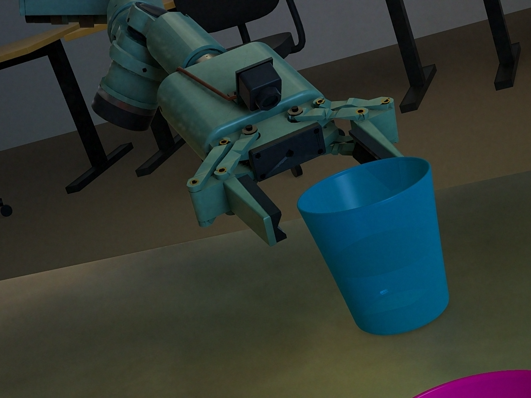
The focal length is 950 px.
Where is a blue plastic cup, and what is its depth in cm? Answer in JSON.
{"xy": [384, 260], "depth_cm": 51.3}
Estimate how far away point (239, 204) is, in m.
0.60
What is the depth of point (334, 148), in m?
0.66
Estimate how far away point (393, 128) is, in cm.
64.7
